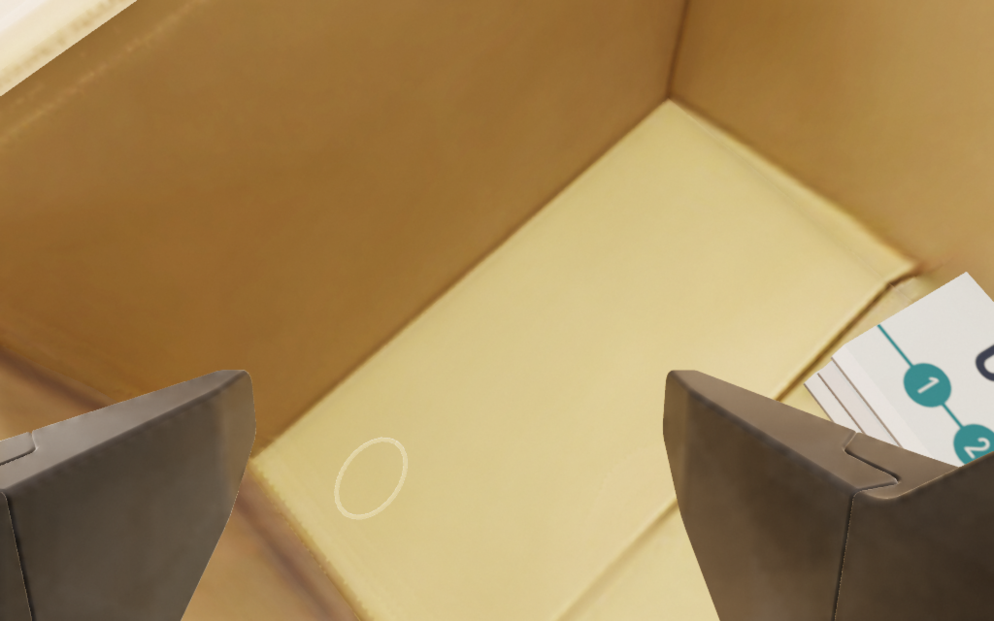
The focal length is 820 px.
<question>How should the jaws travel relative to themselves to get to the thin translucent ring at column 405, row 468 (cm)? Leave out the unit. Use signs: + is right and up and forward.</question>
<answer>(-3.8, -14.0, 23.6)</answer>
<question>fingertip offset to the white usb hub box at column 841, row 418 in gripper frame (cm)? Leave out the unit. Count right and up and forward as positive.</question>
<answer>(16.6, -11.5, 23.8)</answer>
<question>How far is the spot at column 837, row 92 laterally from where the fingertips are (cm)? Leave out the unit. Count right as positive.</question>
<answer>15.7</answer>
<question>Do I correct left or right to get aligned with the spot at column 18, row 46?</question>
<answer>left</answer>
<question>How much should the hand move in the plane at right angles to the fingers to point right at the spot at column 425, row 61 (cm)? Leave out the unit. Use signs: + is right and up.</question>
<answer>(-1.9, 4.5)</answer>
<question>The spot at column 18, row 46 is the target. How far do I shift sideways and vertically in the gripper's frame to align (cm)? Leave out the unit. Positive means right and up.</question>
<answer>(-9.9, 5.0)</answer>
